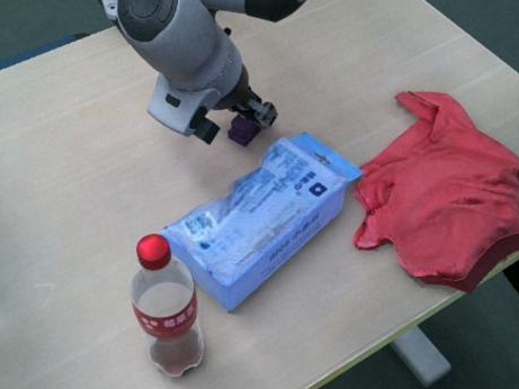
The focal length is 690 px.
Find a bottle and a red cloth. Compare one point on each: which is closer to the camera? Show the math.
Bottle: at (168, 307), depth ≈ 64.9 cm
Red cloth: at (462, 175), depth ≈ 87.8 cm
Depths: 64.9 < 87.8
Closer: bottle
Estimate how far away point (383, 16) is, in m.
1.18
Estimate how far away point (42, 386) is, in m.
0.78
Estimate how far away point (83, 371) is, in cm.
79.0
